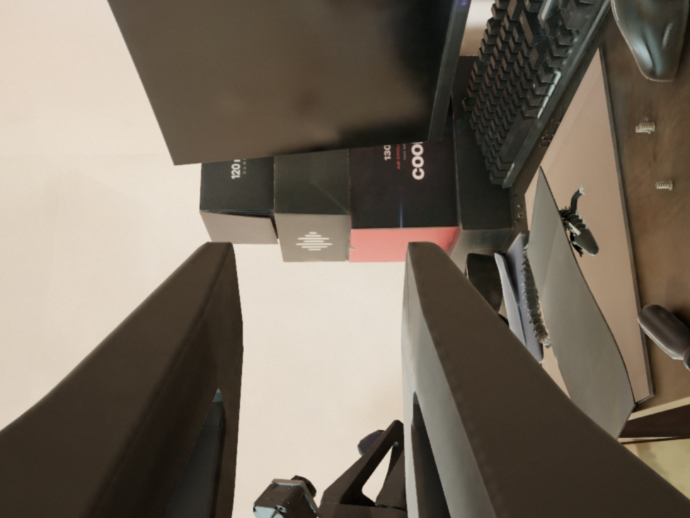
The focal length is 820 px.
How far does the camera sit from the black keyboard at (531, 81)?
[A] 31.3in
[B] 20.9in
[C] 13.9in
[D] 9.3in
[A]
Tell me which of the point at (671, 288) and the dark grey panel at (592, 356) is more distant from the lens.
[A] the point at (671, 288)
[B] the dark grey panel at (592, 356)
[B]
Can you measure the black screwdriver at (662, 319) to the point at (356, 39)?
[A] 78.1in
[B] 16.6in
[C] 36.0in
[B]
Which one is less deep in the scene, the point at (250, 227) or the black screwdriver at (662, 319)?
[A] the point at (250, 227)
[B] the black screwdriver at (662, 319)
[B]
